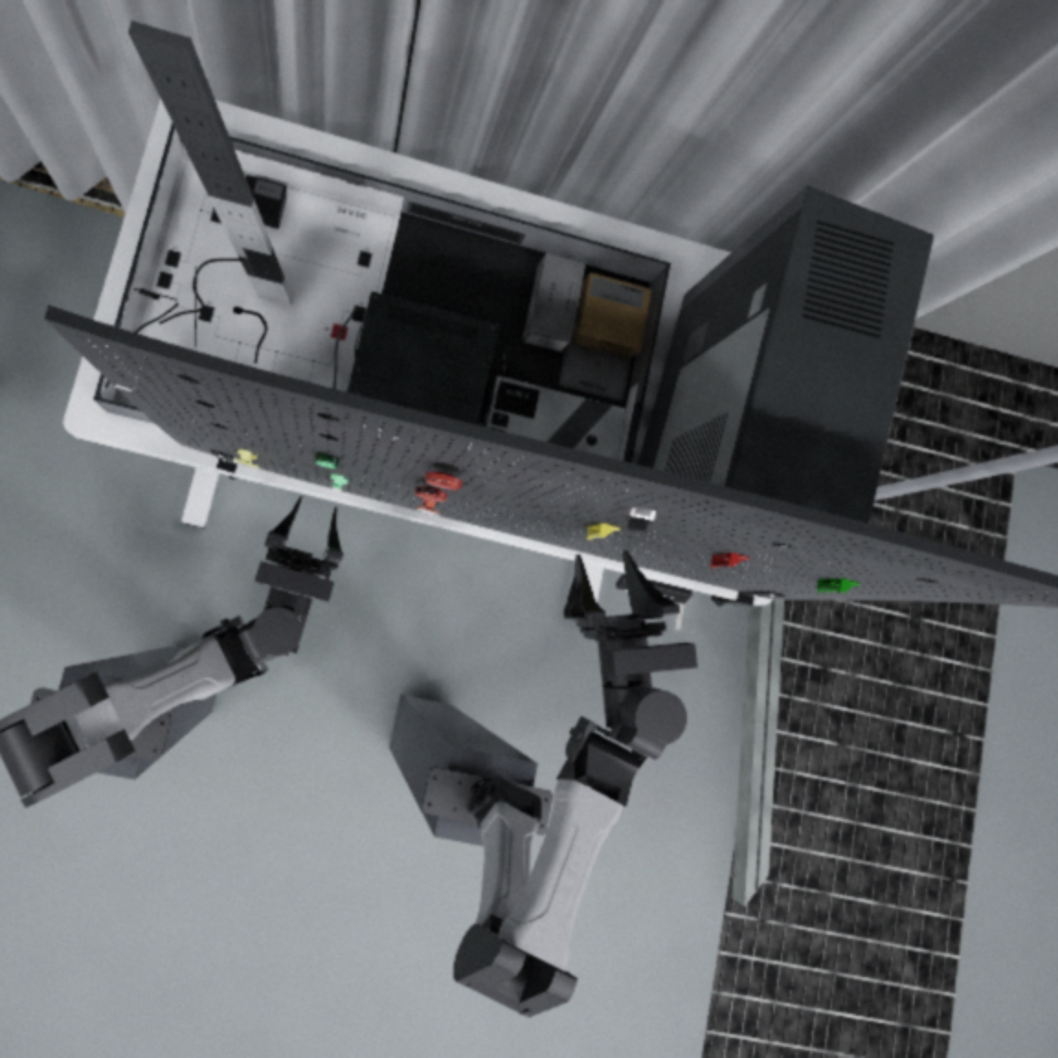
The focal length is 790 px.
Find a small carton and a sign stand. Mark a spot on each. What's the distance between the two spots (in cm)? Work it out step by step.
Small carton: at (601, 320), depth ≈ 129.5 cm
Sign stand: at (886, 491), depth ≈ 139.9 cm
Offset across the image ≈ 59.6 cm
Depth offset = 139.9 - 129.5 = 10.4 cm
Straight-line distance = sqrt(offset across the image^2 + depth offset^2) = sqrt(59.6^2 + 10.4^2) = 60.5 cm
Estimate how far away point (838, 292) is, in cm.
101.3
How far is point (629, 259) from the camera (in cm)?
130.8
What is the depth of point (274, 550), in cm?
98.3
